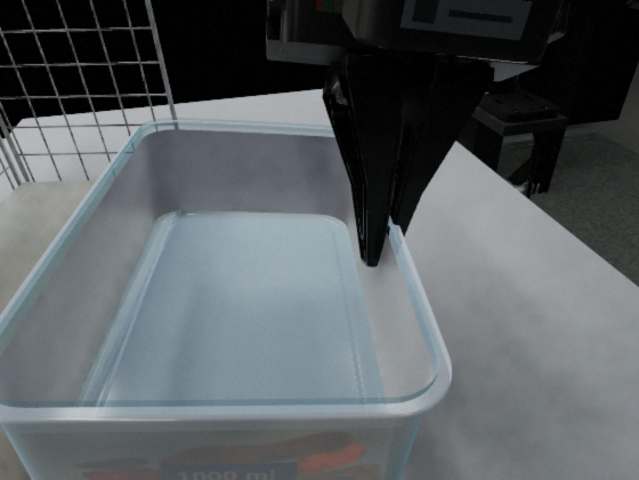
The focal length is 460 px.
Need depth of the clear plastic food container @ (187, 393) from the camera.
The clear plastic food container @ (187, 393) sits about 177 millimetres away.

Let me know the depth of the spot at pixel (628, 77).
Somewhere near 1581 millimetres.

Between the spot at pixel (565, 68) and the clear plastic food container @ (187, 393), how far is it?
Somewhere around 1596 millimetres.

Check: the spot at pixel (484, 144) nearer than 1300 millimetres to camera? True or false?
True

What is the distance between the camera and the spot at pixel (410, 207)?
It's roughly 177 millimetres from the lens.

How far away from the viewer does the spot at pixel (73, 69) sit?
Depth: 1229 millimetres.

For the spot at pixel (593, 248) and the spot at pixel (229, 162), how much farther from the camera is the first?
Around 1129 millimetres, I think.

